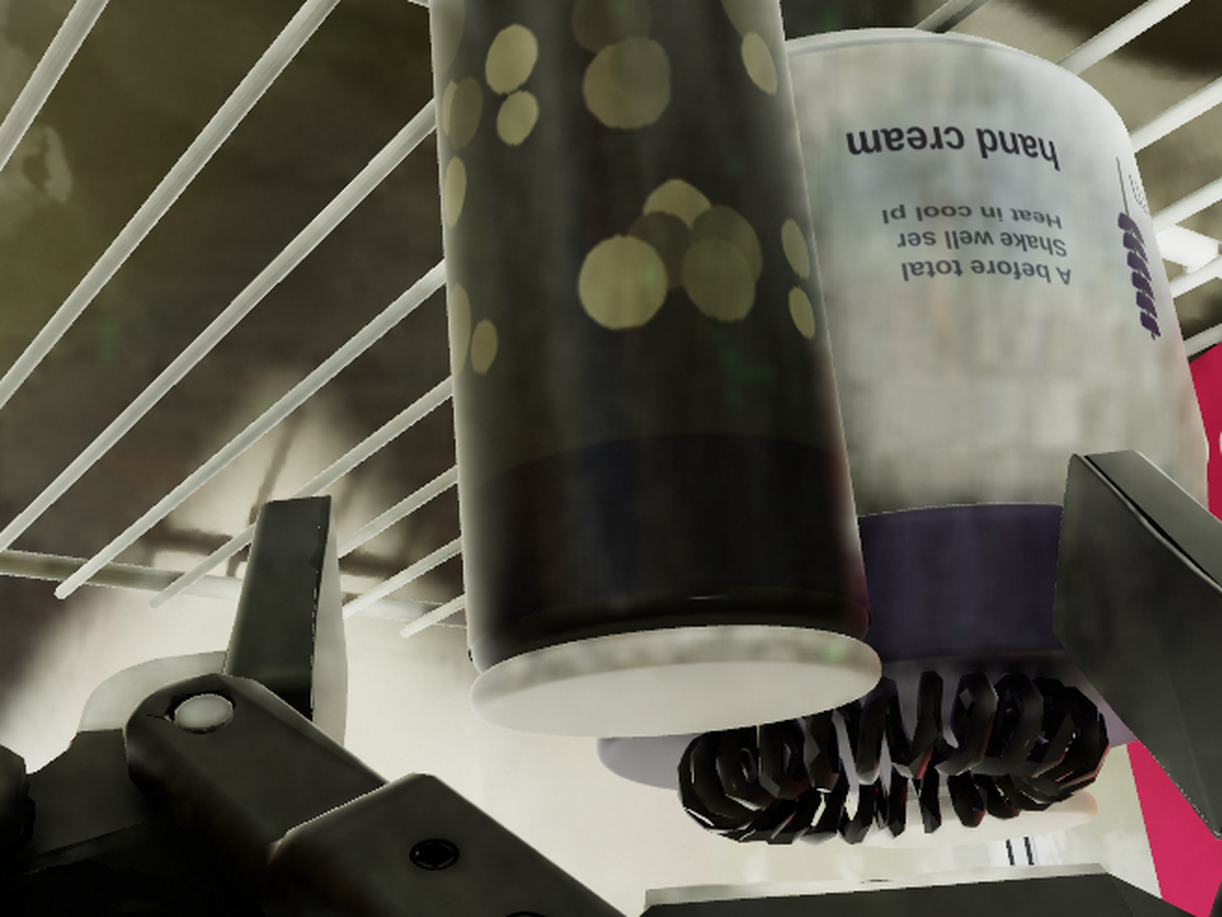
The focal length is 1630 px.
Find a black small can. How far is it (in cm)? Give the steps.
Position in the image: (627, 393)
Edges: (448, 326), (820, 269)
Size in pixels = √((820 - 448)² + (326 - 269)²) = 376 px
Physical size ≈ 3.9 cm
Distance from the camera = focal length · physical size / size in pixels = 1630 · 3.9 / 376 = 16.9 cm
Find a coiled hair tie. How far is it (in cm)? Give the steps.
Position in the image: (982, 730)
Edges: (679, 784), (1106, 729)
Size in pixels = √((1106 - 679)² + (784 - 729)²) = 431 px
Physical size ≈ 5.1 cm
Distance from the camera = focal length · physical size / size in pixels = 1630 · 5.1 / 431 = 19.3 cm
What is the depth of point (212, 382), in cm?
49.7
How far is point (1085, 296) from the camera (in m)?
0.204
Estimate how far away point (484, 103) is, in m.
0.174
